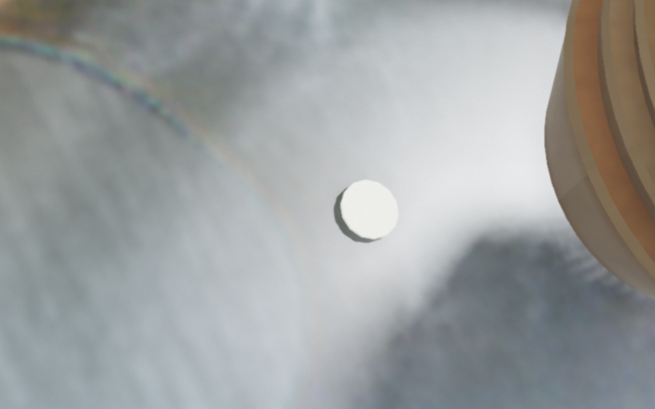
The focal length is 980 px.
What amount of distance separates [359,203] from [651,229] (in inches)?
2.81

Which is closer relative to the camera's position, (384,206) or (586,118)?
(586,118)

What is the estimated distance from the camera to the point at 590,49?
0.238 m

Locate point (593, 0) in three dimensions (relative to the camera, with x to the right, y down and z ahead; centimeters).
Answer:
(6.5, -5.0, 24.3)

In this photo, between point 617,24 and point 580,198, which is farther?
point 580,198

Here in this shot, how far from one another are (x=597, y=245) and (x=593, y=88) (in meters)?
0.048

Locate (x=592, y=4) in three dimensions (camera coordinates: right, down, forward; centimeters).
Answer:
(6.5, -4.9, 24.3)

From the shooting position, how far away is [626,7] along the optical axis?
0.227 metres

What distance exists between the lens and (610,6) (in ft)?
0.745

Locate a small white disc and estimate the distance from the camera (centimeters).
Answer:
(380,215), 25.4 centimeters

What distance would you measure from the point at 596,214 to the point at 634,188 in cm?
1.7

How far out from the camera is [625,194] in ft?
0.755

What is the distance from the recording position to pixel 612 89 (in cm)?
22.3

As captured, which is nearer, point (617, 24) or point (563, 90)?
point (617, 24)

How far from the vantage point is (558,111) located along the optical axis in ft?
0.834

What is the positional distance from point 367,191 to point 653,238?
0.071 m

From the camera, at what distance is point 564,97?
9.74 inches

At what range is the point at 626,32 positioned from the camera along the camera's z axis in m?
0.224
